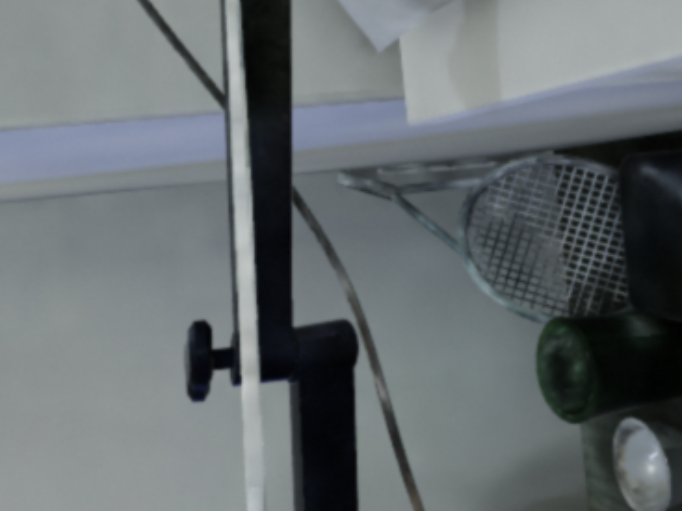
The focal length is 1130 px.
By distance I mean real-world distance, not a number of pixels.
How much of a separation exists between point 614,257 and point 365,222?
1.210 feet

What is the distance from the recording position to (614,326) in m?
1.582

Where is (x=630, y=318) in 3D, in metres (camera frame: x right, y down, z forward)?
(0.396, 0.087, 1.608)

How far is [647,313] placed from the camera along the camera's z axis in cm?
162.9

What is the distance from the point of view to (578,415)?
1.583m

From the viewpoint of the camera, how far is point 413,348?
1793 millimetres

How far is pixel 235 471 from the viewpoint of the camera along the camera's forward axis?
1685mm

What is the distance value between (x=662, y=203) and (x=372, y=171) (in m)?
0.433

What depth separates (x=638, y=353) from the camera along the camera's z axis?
156.6cm

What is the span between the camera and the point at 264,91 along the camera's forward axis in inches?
17.91

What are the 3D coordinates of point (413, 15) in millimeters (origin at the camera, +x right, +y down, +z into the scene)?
(35, -118, 563)

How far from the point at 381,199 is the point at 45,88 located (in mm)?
1217

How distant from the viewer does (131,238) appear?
1627 mm

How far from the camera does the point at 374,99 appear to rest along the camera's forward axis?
646 millimetres

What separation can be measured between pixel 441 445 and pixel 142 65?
4.286ft

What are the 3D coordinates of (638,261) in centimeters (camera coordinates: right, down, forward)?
(41.1, 0.8, 162.9)

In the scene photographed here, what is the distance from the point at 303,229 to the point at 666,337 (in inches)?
21.08
